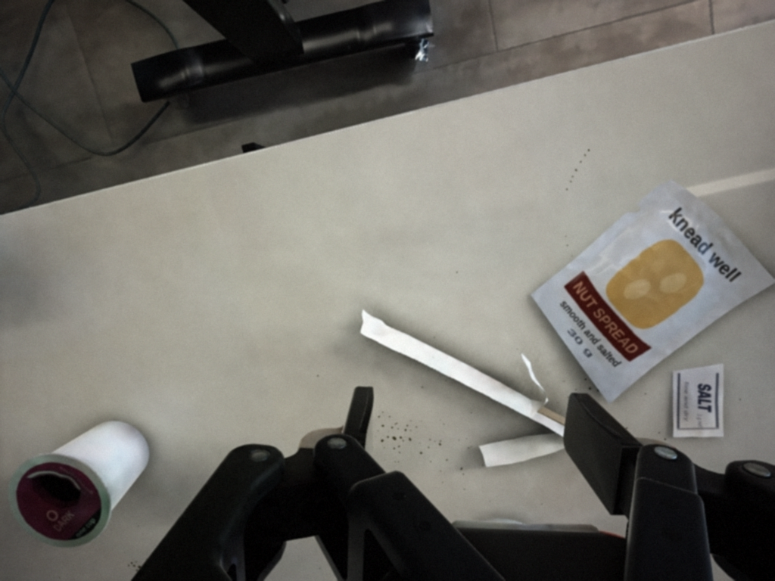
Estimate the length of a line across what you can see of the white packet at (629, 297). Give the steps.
Actual size: about 9.6 cm
Edges: (566, 344), (727, 226)
Size in the image = sqrt((727 - 566)^2 + (344 - 226)^2) = 200 px
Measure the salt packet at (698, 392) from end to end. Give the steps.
Actual size: about 3.9 cm
Edges: (698, 367), (698, 437)
Size in the image = 437 - 367 = 70 px
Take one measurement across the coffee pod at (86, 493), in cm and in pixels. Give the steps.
Actual size: about 4.5 cm
Edges: (63, 445), (104, 529)
Size in the image = sqrt((104 - 63)^2 + (529 - 445)^2) = 93 px
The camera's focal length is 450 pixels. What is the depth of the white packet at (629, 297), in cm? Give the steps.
Distance = focal length * actual size / size in the image = 450 * 9.6 / 200 = 21.6 cm
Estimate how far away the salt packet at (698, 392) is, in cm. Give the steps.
Distance = focal length * actual size / size in the image = 450 * 3.9 / 70 = 25.1 cm
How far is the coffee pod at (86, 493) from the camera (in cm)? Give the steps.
Distance = focal length * actual size / size in the image = 450 * 4.5 / 93 = 21.8 cm
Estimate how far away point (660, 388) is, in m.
0.24
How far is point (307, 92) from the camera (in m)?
1.03
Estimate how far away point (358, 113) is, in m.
1.03
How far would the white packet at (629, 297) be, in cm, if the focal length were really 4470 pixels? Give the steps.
Distance = focal length * actual size / size in the image = 4470 * 9.6 / 200 = 214.6 cm
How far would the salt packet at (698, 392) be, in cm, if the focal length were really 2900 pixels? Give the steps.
Distance = focal length * actual size / size in the image = 2900 * 3.9 / 70 = 161.6 cm
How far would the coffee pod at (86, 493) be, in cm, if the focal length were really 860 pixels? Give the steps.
Distance = focal length * actual size / size in the image = 860 * 4.5 / 93 = 41.6 cm
